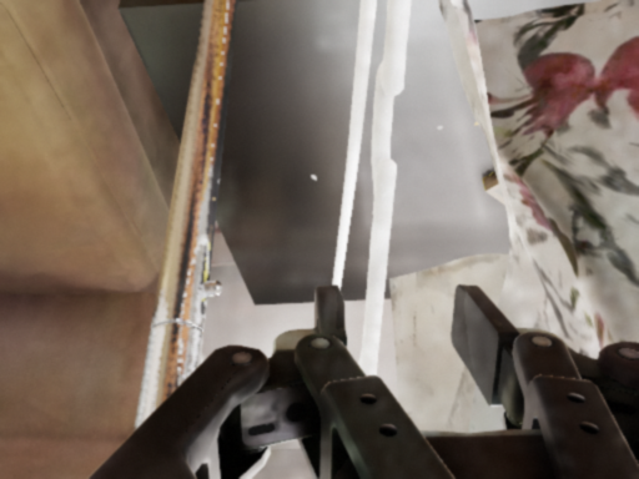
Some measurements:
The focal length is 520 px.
Looking at this photo, is the clothes rack near (x=212, y=61) farther from the camera than the white clothes hanger near (x=377, y=273)? -> yes
If you stretched a string from the clothes rack near (x=212, y=61) straight to the white clothes hanger near (x=377, y=273), how long would it be in centimetres? Reply in plain English. -> Looks like 21.3 centimetres.
Which is nearest the camera out of the spot at pixel (x=241, y=338) and the spot at pixel (x=214, y=448)? Reply in plain English. -> The spot at pixel (x=214, y=448) is the nearer one.
Range to the spot at pixel (x=160, y=21) in centimetres? Reply in plain English. -> Its depth is about 43.3 centimetres.
Give me the range from the camera to the spot at pixel (x=230, y=26). Report lengths in centimetres. Reply in plain English. -> Approximately 36.5 centimetres.
How far is the spot at pixel (x=594, y=141) located from the spot at pixel (x=241, y=338) in centimetres? Reply in plain English. -> 110.0 centimetres or so.
